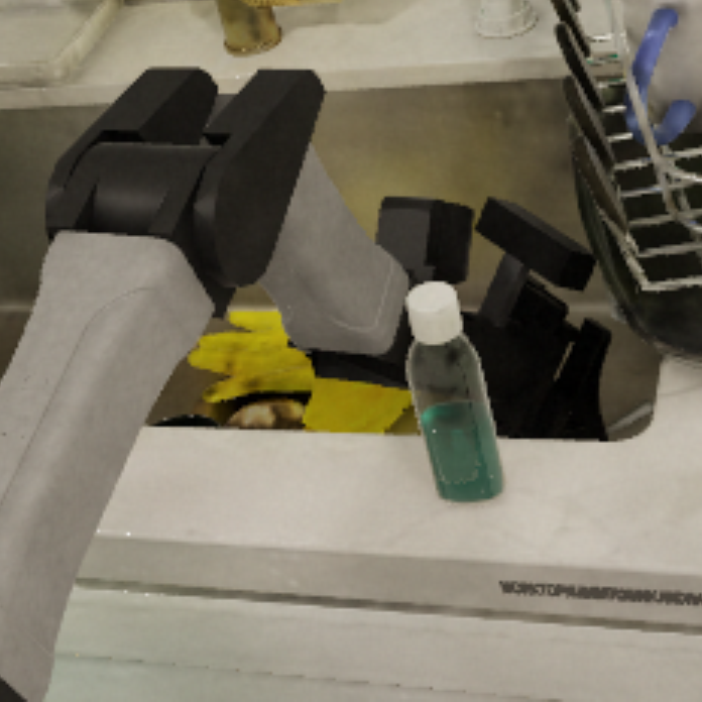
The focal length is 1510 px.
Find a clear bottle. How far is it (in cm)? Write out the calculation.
Position in the image: (446, 446)
Edges: (415, 402), (483, 387)
Span in pixels = sqrt((483 - 415)**2 + (402 - 387)**2) = 70 px
Actual span ~ 3.3 cm
Depth = focal length * actual span / span in pixels = 1510 * 3.3 / 70 = 71.2 cm
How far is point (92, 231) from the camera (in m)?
0.680
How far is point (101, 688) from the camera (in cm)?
91.5
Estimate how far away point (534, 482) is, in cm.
75.2
